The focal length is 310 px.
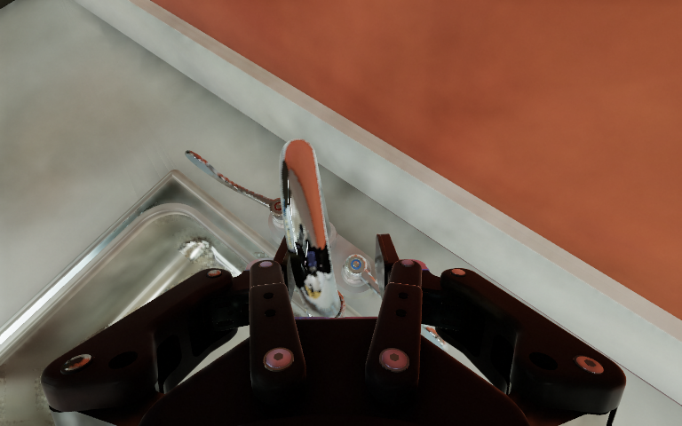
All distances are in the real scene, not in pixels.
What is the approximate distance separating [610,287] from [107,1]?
2.311 feet

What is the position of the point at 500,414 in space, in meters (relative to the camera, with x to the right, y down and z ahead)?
(0.033, 0.041, 0.064)

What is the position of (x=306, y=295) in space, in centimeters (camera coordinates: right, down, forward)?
(-1.6, 3.8, 14.2)

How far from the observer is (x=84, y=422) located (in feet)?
0.233

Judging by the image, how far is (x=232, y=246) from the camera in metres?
0.379

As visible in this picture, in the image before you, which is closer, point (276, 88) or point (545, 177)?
point (545, 177)

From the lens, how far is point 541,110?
181 millimetres

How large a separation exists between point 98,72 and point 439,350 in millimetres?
648

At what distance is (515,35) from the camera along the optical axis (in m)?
0.159

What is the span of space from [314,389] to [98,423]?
0.160ft

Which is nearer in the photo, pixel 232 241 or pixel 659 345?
pixel 659 345

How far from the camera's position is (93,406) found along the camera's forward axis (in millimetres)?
71

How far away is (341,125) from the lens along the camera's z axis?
1.052 ft

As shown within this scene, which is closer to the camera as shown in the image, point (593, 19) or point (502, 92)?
point (593, 19)

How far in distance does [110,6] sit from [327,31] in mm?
439

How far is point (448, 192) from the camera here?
0.288 meters

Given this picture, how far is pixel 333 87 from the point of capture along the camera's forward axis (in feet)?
0.969
